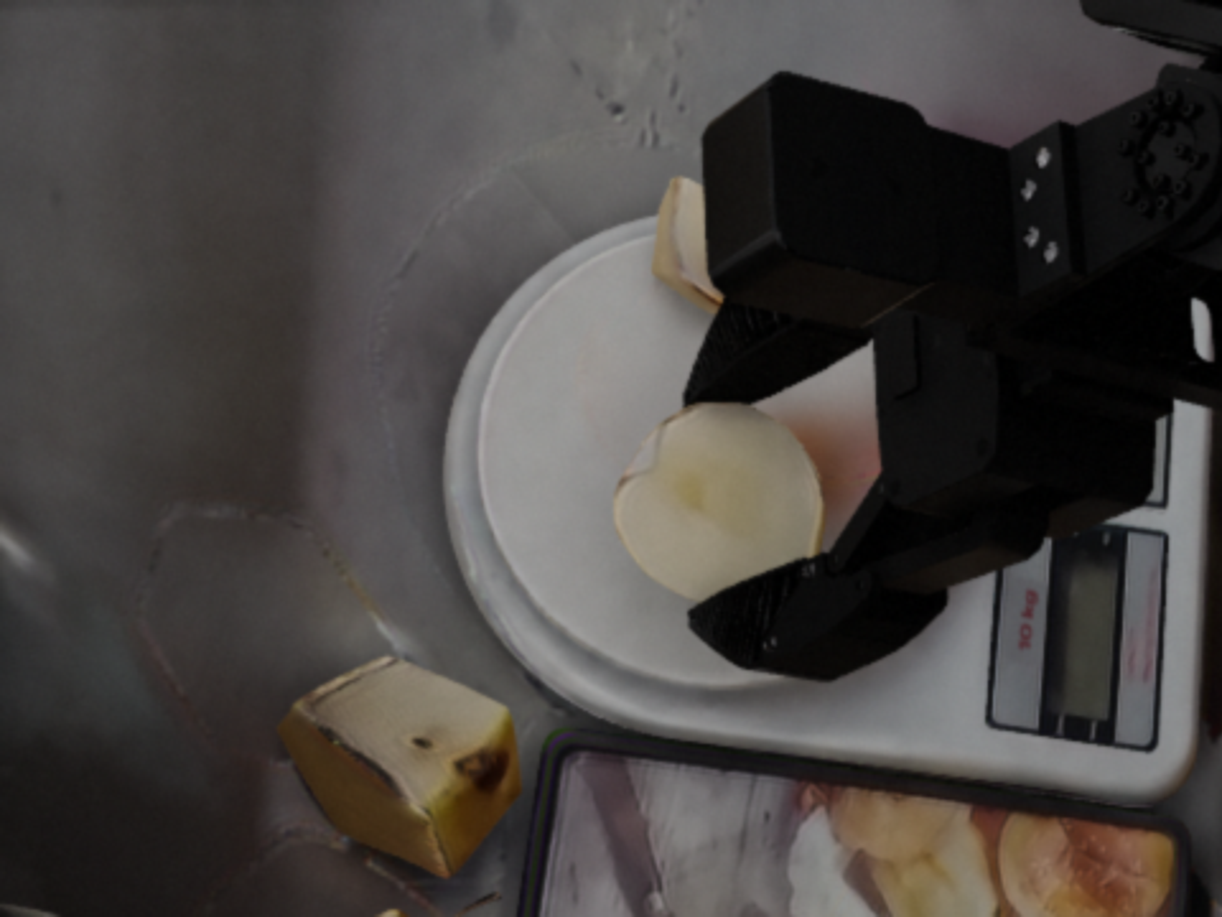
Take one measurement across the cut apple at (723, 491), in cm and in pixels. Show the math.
True size ~ 6.0 cm
Endpoints: (618, 534), (809, 457)
Apparent size = sqrt((809 - 618)**2 + (534 - 457)**2) = 206 px
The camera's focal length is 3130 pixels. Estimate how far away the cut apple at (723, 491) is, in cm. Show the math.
Depth = focal length * true size / apparent size = 3130 * 6.0 / 206 = 91.2 cm
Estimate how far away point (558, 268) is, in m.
1.005
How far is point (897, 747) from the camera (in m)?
0.965
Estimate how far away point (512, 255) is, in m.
1.031
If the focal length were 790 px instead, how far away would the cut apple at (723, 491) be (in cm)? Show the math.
Depth = focal length * true size / apparent size = 790 * 6.0 / 206 = 23.0 cm
